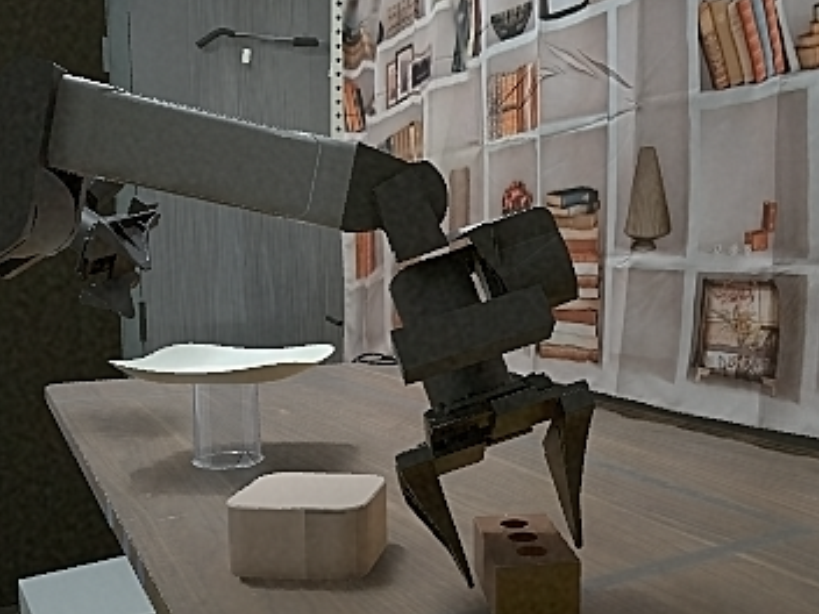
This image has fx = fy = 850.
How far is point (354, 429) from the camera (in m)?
1.126
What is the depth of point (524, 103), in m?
1.389
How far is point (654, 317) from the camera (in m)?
1.152
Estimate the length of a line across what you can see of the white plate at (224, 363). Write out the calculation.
Actual size ≈ 20.4 cm
Edge pixels: (111, 363), (318, 363)
Size in pixels = 318 - 111 = 207 px
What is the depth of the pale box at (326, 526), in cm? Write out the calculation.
Actual size ≈ 11.5 cm
Edge pixels: (228, 526), (385, 526)
Size in pixels = 385 - 228 = 157 px
Depth = focal length · actual size / size in pixels = 850 · 11.5 / 157 = 62.3 cm
